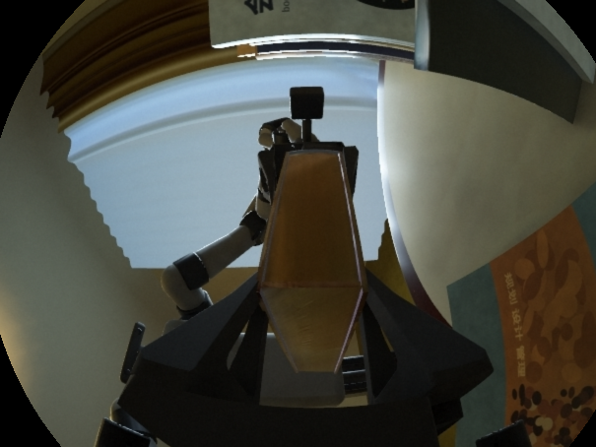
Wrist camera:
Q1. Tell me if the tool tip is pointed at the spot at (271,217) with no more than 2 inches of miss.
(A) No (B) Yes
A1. (B) Yes

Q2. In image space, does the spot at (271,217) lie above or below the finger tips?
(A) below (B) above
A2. (B) above

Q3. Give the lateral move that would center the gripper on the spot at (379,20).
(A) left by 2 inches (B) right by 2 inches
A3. (B) right by 2 inches

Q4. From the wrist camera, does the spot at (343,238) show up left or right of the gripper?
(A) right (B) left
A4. (A) right

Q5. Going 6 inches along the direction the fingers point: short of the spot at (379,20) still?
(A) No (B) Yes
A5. (A) No

